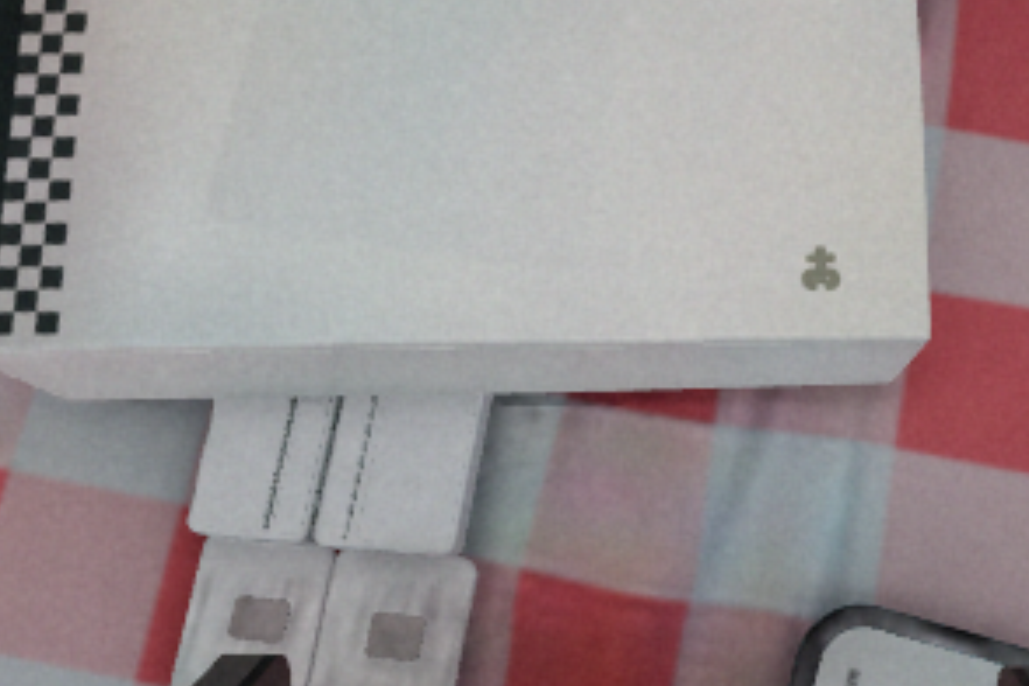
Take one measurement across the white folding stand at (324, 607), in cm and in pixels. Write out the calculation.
Actual size ≈ 6.3 cm
Opposite edges: (193, 592), (468, 624)
Apparent size = √((468 - 193)² + (624 - 592)²) = 277 px
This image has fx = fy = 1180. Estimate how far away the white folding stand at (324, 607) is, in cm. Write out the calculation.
Distance = focal length · actual size / apparent size = 1180 · 6.3 / 277 = 26.8 cm
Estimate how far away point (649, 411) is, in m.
0.281
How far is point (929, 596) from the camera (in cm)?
27.2
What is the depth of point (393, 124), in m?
0.231
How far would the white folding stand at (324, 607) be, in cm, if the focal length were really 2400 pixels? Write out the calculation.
Distance = focal length · actual size / apparent size = 2400 · 6.3 / 277 = 54.6 cm
